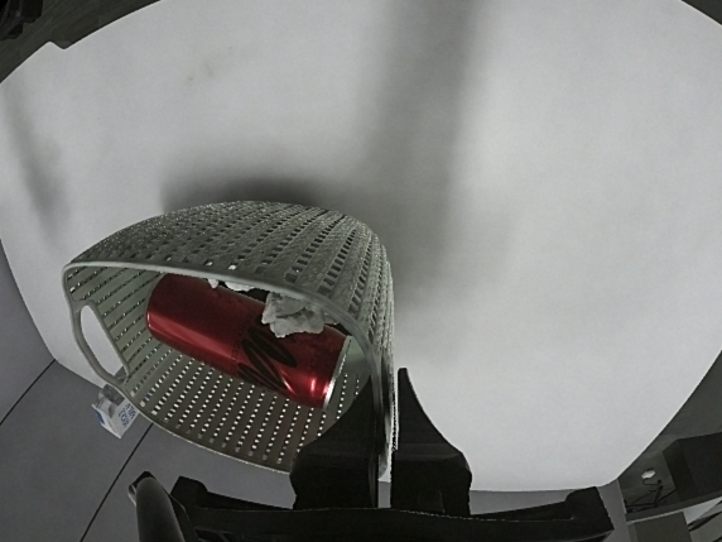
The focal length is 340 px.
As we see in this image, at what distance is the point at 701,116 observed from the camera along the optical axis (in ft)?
0.427

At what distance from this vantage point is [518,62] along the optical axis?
161 mm

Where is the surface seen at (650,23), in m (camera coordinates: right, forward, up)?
(0.181, 0.115, 0.168)

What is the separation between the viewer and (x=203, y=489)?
9.2 centimetres

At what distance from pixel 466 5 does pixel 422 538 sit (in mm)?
246

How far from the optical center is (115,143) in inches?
9.90

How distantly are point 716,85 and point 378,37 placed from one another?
25.0 cm

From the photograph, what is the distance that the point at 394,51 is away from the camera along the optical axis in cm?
17.6

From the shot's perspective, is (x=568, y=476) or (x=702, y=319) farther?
(x=568, y=476)

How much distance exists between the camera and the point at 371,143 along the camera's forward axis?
0.209 meters

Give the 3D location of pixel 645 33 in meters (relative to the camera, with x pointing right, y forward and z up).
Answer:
(0.177, 0.121, 0.160)

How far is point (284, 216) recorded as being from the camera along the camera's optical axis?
6.25 inches

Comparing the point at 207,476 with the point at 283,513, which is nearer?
the point at 283,513

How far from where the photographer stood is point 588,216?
0.194 metres

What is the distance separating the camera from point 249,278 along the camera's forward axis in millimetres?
107

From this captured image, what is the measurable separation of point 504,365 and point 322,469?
0.782 ft

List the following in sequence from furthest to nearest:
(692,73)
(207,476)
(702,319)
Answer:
(207,476), (702,319), (692,73)

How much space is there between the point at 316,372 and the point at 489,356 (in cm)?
16.1

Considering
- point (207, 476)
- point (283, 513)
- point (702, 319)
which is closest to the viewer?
point (283, 513)

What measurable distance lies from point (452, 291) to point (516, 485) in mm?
357

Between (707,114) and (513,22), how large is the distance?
0.533 feet

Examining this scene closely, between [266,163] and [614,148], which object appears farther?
[266,163]

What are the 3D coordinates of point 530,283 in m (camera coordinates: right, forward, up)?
(0.127, 0.229, -0.009)
